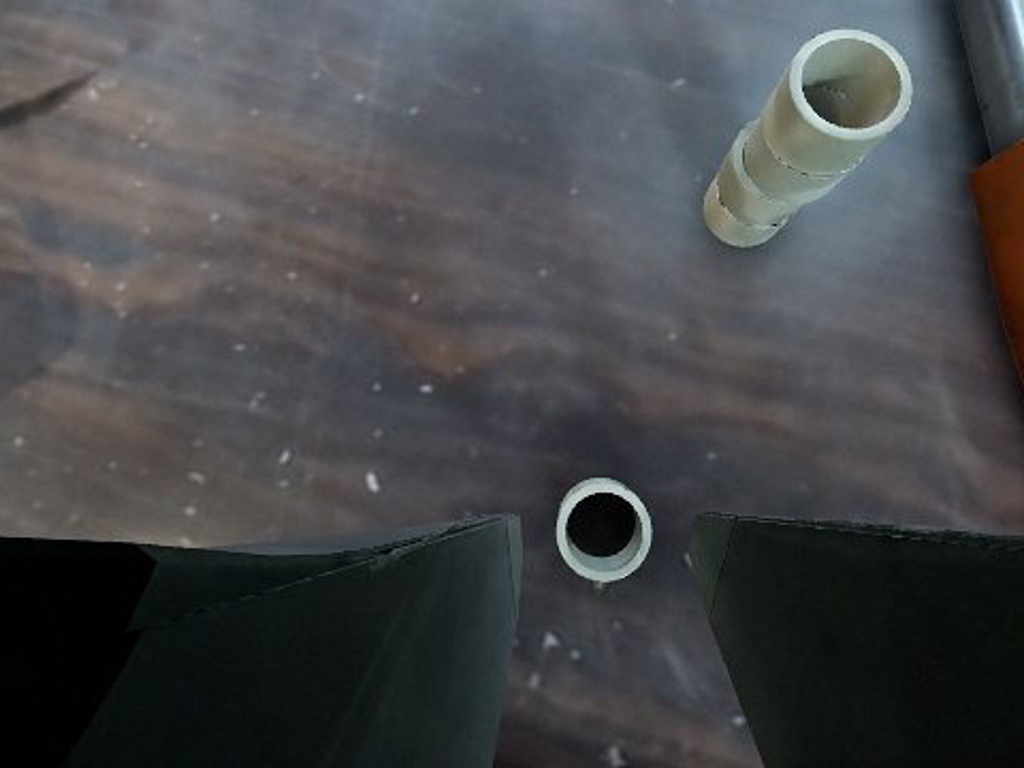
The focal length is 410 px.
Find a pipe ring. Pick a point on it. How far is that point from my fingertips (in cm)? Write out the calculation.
Where the fingertips would meet: at (607, 507), depth ~ 8.0 cm
Pipe ring: at (598, 564), depth ~ 9.4 cm
Forward = object depth - fingertip depth = 9.4 - 8.0 = 1.4 cm
Right of the fingertips ~ -0.1 cm
Down from the fingertips ~ 1.8 cm
Straight-line distance = sqrt(forward**2 + right**2 + down**2) = sqrt(1.4**2 + (-0.1)**2 + 1.8**2) = 2.3 cm
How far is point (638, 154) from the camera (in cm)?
11.2
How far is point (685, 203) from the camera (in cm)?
11.0
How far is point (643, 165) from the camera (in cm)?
11.1
